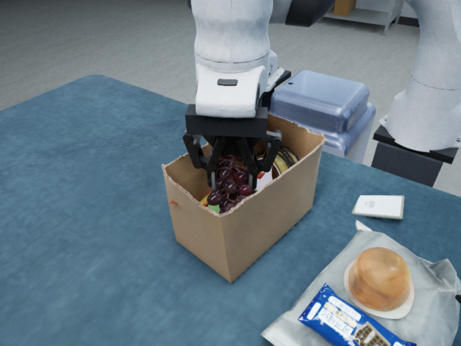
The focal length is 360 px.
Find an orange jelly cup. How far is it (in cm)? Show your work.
Position in the image: (385, 278)
Endpoints: (370, 313), (391, 250)
Size in pixels = sqrt((391 - 370)**2 + (313 - 250)**2) = 66 px
True size ~ 8.5 cm
Distance = focal length * true size / size in pixels = 360 * 8.5 / 66 = 46.4 cm
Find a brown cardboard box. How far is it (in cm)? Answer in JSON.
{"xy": [197, 223], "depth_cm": 50.5}
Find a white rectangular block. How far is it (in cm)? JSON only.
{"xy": [382, 206], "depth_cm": 65.1}
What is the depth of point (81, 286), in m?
0.547
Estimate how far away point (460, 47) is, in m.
0.660
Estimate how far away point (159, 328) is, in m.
0.493
